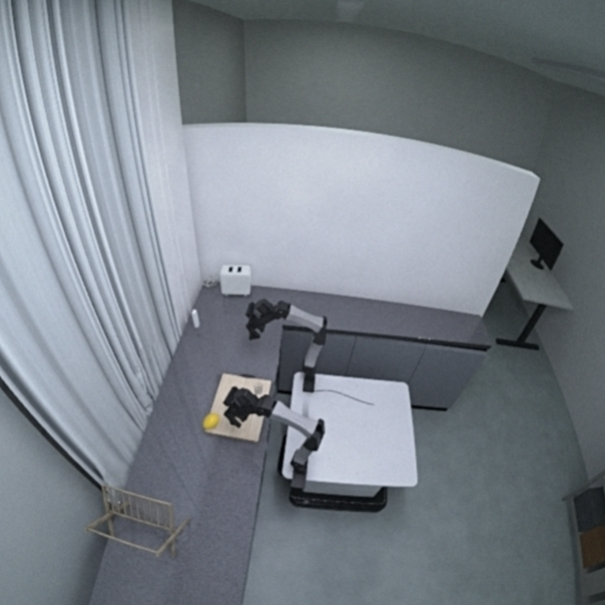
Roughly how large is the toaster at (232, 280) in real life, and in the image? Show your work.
Physical size ≈ 20.4 cm
Edges: (220, 280), (250, 280)
Size in the image = 250 - 220 = 30 px
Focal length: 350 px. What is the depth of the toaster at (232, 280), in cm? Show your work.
Distance from the camera = focal length · physical size / size in the image = 350 · 20.4 / 30 = 238.0 cm
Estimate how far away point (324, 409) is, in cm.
191.0
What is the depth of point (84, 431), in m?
1.161
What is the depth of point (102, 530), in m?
1.471
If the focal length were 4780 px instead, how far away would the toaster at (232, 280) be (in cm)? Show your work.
Distance from the camera = focal length · physical size / size in the image = 4780 · 20.4 / 30 = 3250.4 cm
